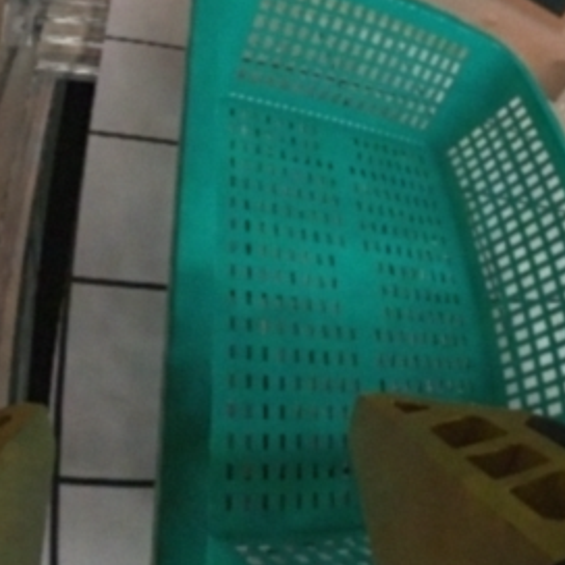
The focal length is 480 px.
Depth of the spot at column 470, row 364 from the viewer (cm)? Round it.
30 centimetres
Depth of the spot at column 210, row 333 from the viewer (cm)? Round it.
13 centimetres
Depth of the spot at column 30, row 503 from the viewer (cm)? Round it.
7 centimetres
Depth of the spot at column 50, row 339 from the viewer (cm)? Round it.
28 centimetres
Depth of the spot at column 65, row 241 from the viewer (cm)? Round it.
31 centimetres
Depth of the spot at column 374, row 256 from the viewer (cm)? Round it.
31 centimetres
